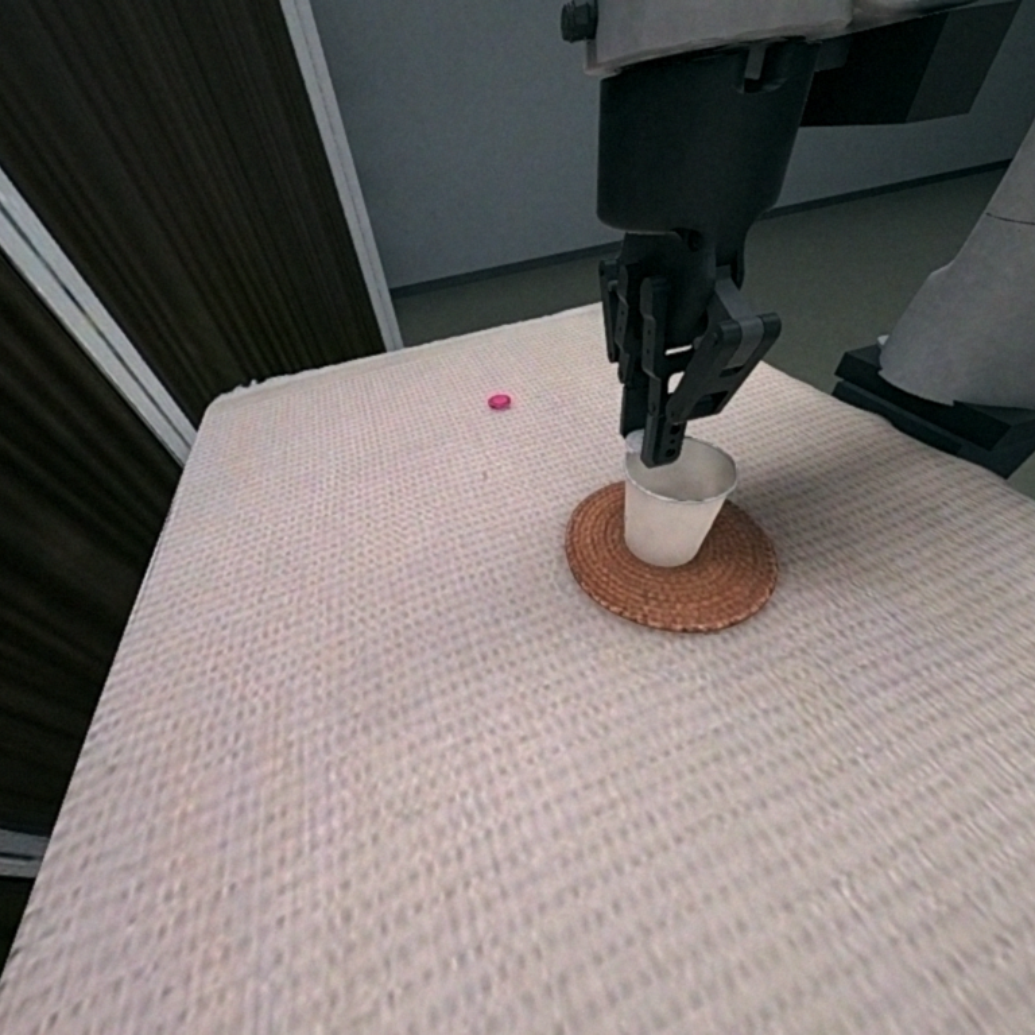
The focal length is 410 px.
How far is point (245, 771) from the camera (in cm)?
24.2
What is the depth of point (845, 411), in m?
0.436
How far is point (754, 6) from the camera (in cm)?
11.6
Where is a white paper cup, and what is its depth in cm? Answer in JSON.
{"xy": [682, 522], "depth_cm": 26.7}
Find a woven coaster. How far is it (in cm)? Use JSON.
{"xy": [745, 557], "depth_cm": 30.8}
